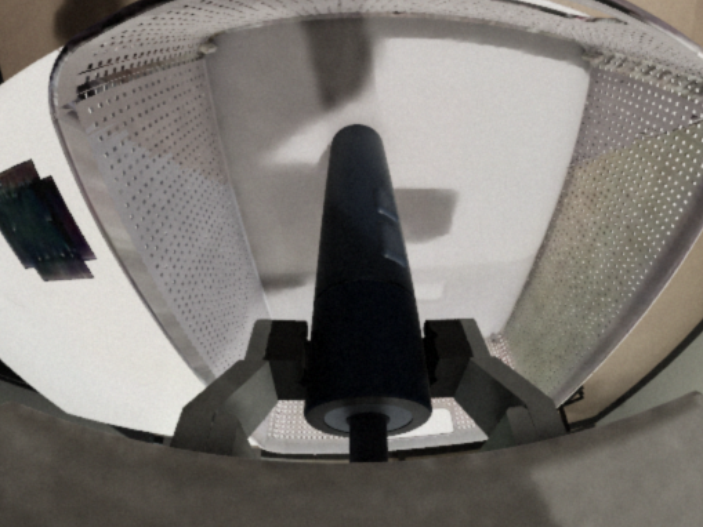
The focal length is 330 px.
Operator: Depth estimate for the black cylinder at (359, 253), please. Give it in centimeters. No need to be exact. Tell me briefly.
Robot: Close to 10 cm.
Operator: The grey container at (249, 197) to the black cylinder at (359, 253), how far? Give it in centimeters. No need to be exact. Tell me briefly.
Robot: approx 16 cm
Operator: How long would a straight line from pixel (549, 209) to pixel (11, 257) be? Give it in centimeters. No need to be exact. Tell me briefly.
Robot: Somewhere around 58 cm.
